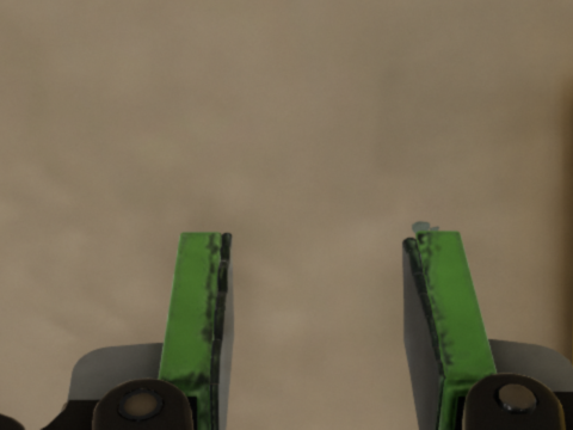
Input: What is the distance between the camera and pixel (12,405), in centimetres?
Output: 21.6 centimetres
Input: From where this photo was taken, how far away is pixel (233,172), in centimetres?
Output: 18.3 centimetres
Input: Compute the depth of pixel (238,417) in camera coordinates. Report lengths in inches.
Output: 8.6 inches
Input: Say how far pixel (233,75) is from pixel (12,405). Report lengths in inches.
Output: 4.1 inches
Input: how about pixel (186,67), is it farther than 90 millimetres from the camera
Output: yes
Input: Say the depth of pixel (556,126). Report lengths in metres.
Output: 0.178 metres
